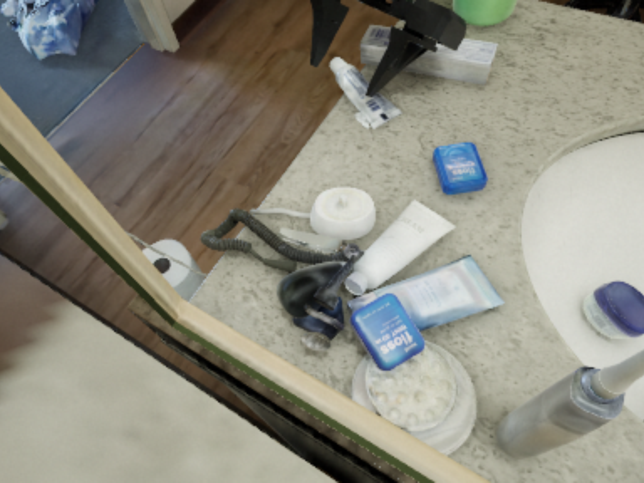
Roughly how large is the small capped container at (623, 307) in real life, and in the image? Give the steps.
Actual span ≈ 5.8 cm
Edge pixels: (600, 332), (640, 292)
Span in pixels = √((640 − 600)² + (332 − 292)²) = 57 px
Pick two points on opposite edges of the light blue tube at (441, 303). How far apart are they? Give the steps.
Actual span ≈ 4.7 cm
Edge pixels: (429, 271), (448, 321)
Span in pixels = √((448 − 429)² + (321 − 271)²) = 53 px
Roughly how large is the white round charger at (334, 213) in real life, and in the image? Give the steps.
Actual span ≈ 5.9 cm
Edge pixels: (310, 213), (375, 213)
Span in pixels = 375 − 310 = 65 px
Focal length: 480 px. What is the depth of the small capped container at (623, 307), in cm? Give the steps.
Distance = focal length × actual span ÷ span in pixels = 480 × 5.8 ÷ 57 = 48.8 cm
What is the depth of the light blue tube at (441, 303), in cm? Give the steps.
Distance = focal length × actual span ÷ span in pixels = 480 × 4.7 ÷ 53 = 42.6 cm
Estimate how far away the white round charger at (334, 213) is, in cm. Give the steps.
Distance = focal length × actual span ÷ span in pixels = 480 × 5.9 ÷ 65 = 43.6 cm
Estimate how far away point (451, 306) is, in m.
0.393
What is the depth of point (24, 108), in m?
1.952
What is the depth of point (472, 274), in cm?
41.4
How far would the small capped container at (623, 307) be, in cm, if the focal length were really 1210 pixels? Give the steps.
Distance = focal length × actual span ÷ span in pixels = 1210 × 5.8 ÷ 57 = 123.1 cm
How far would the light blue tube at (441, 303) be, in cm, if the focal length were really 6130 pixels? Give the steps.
Distance = focal length × actual span ÷ span in pixels = 6130 × 4.7 ÷ 53 = 543.6 cm
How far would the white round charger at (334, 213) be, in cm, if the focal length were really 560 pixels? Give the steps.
Distance = focal length × actual span ÷ span in pixels = 560 × 5.9 ÷ 65 = 50.8 cm
